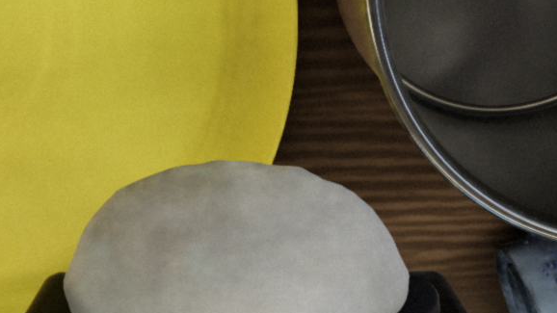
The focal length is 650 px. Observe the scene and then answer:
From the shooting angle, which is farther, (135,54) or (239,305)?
(135,54)

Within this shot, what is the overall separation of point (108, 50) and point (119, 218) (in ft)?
0.34

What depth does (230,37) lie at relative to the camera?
0.16 metres

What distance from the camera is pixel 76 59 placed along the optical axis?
0.16 m

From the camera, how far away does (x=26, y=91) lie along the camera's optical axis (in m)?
0.16

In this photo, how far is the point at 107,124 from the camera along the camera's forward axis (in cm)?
16.7

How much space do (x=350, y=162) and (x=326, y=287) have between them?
0.12 metres

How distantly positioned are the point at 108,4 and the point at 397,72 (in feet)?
0.28

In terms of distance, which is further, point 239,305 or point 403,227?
point 403,227

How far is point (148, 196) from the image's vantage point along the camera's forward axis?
6.6 cm

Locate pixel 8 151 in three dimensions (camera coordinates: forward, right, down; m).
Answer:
(0.168, -0.071, -0.001)

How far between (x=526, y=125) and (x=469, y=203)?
28 millimetres

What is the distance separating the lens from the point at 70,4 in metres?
0.16

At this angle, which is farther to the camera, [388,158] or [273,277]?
[388,158]

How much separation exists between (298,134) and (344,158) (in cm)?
1.5

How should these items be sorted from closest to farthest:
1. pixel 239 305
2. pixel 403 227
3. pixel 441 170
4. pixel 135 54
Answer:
pixel 239 305
pixel 441 170
pixel 135 54
pixel 403 227

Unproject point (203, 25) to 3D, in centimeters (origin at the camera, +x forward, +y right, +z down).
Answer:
(16.2, -1.9, -3.3)

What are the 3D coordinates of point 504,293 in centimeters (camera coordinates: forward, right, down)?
(19.2, 6.5, 3.9)

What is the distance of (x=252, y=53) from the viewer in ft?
0.53

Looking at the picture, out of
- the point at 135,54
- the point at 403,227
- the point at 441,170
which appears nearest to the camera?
the point at 441,170

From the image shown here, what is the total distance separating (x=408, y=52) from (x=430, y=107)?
0.051 ft

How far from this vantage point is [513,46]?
0.17m

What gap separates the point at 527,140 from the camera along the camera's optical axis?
16.0 cm
